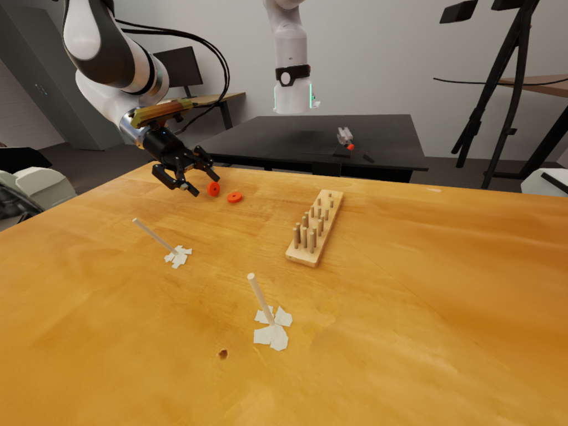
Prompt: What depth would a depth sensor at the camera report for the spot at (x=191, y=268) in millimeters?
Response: 314 millimetres

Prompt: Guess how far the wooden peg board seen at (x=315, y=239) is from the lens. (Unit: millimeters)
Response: 297 millimetres

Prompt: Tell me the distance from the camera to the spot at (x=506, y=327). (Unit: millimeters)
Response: 208 millimetres

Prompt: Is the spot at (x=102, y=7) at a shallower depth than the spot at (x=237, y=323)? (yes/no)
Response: no

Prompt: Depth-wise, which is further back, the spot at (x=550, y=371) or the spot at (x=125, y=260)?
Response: the spot at (x=125, y=260)

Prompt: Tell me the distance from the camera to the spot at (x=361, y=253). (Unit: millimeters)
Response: 305 millimetres

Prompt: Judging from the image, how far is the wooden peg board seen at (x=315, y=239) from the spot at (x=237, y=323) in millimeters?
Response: 157 millimetres

